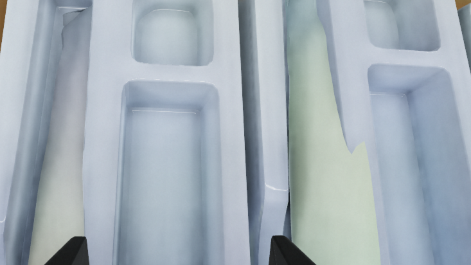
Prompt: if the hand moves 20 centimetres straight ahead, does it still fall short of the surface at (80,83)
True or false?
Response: false

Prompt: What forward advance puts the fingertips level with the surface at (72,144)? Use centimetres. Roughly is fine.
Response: 8

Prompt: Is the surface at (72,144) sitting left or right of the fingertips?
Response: left

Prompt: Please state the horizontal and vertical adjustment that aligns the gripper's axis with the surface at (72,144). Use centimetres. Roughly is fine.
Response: 4 left / 2 down

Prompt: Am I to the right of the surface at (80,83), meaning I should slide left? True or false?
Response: true

